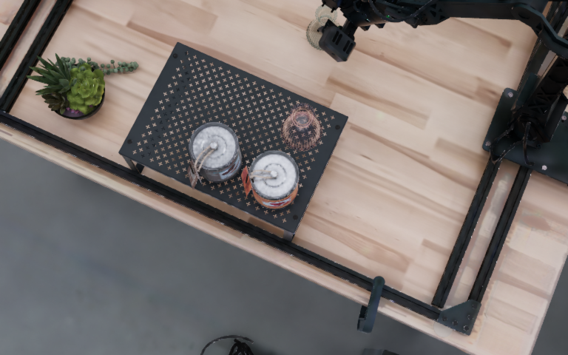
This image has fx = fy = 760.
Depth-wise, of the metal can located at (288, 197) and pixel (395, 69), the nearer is the metal can located at (288, 197).
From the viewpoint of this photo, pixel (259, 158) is 1.17 meters away.
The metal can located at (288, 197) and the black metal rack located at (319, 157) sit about 0.12 meters from each other.
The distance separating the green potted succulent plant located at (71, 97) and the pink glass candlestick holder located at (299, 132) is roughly 0.43 meters.
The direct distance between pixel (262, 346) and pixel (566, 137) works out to 1.08 meters.
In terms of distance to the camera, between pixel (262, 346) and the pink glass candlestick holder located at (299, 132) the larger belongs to pixel (262, 346).
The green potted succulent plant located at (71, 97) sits 1.36 meters from the camera.
